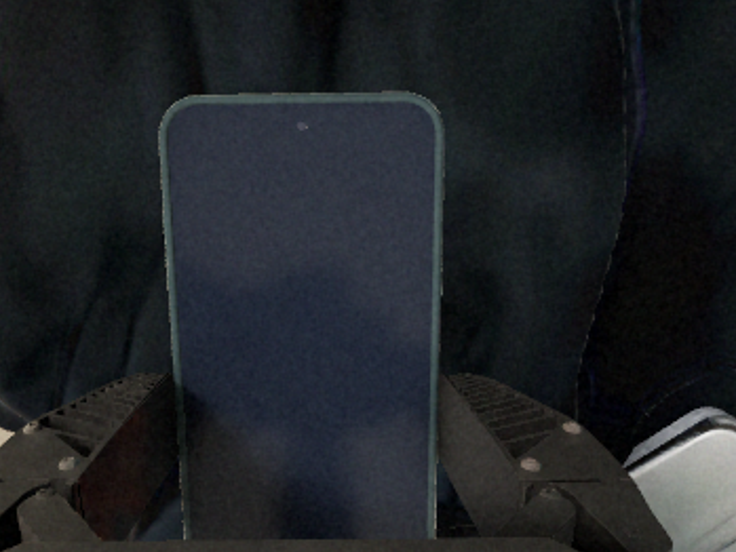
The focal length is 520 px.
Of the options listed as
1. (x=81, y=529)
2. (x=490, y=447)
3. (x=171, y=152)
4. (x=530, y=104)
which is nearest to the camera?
(x=81, y=529)

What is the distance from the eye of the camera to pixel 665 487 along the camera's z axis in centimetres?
23.5

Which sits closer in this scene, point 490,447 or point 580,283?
point 490,447

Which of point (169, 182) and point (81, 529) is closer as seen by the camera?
point (81, 529)

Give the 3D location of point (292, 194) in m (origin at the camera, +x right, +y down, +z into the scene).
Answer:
(-0.021, -0.022, 0.144)

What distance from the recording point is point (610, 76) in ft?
0.649

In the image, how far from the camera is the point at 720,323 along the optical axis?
247 mm

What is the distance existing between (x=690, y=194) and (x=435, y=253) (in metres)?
0.151

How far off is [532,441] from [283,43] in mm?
175

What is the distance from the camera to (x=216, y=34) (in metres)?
0.206

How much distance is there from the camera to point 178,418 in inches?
5.73

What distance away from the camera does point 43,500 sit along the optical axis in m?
0.084

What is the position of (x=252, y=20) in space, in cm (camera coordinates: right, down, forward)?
(-4.6, -9.9, 20.6)

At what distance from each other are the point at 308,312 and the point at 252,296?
0.017 metres

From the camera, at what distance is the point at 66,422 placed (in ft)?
0.378

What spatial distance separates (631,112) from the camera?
0.225 metres

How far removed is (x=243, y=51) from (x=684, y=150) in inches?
7.20

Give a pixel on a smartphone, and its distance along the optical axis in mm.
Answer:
(264,342), 147 mm
